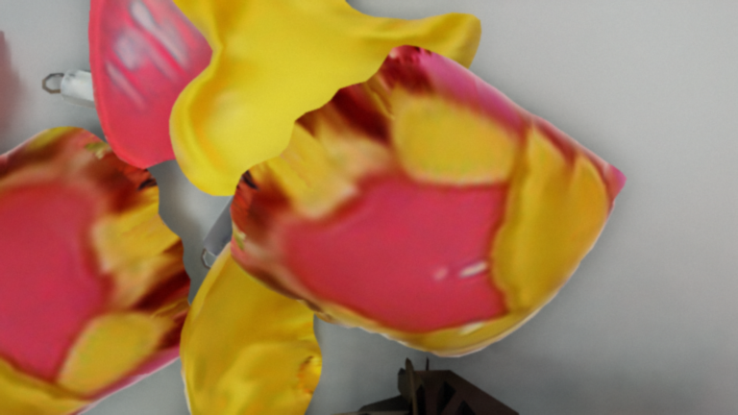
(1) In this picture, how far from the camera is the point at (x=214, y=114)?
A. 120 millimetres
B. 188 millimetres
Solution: A. 120 millimetres
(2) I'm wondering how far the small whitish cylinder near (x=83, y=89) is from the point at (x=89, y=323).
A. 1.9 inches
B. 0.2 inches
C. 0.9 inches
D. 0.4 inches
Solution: A. 1.9 inches
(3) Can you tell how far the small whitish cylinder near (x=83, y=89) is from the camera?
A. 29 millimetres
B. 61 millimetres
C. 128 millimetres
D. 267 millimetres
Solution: C. 128 millimetres
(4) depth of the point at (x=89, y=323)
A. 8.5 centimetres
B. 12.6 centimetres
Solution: B. 12.6 centimetres
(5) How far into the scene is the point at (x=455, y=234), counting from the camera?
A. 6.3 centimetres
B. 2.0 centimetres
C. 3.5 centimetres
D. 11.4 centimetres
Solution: D. 11.4 centimetres
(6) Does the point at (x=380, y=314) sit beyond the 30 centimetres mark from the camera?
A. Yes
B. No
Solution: B. No
